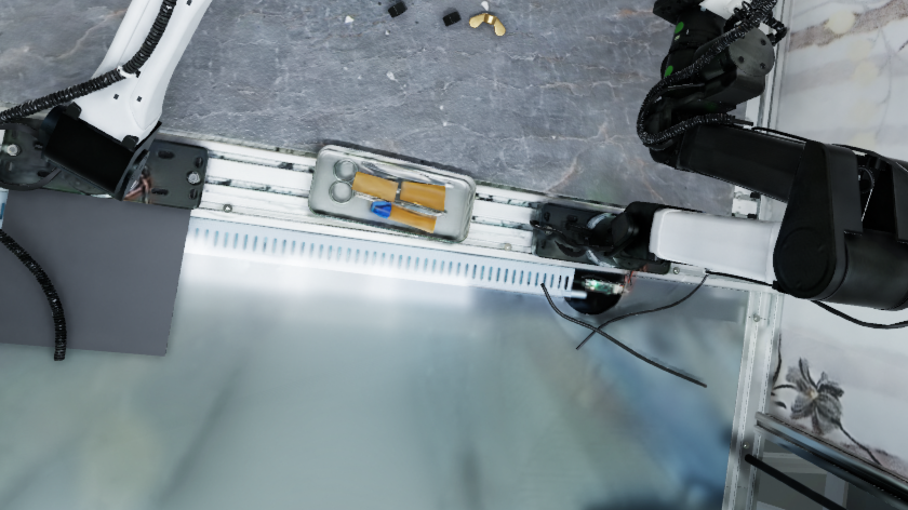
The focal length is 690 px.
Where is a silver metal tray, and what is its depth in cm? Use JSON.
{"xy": [464, 203], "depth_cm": 87.2}
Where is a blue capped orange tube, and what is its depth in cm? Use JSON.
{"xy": [429, 225], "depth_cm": 85.4}
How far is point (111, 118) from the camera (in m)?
0.595
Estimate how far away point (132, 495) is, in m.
0.760
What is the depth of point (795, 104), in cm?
105.4
